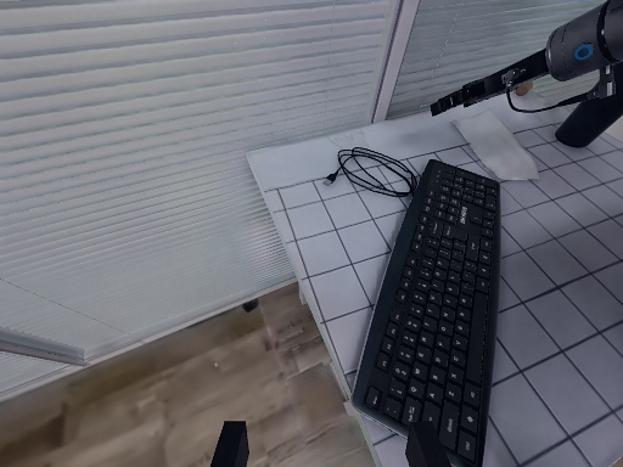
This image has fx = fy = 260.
How far is the coiled black keyboard cable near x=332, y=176 from the end of the gripper fingers?
(a) 43.2 centimetres
(b) 77.2 centimetres
Answer: a
Does the black keyboard near x=427, y=286 lie on the left-hand or right-hand side of the gripper?
(a) left
(b) right
Answer: b
Give the along-axis distance from the fingertip plane to the black keyboard near x=427, y=286.
(a) 35.8 centimetres
(b) 16.2 centimetres
(c) 53.2 centimetres
(d) 24.1 centimetres
Answer: d
remaining end effector advance to the point at x=445, y=369?
(a) 62.2 centimetres
(b) 39.8 centimetres
(c) 25.5 centimetres
(d) 16.4 centimetres
Answer: d
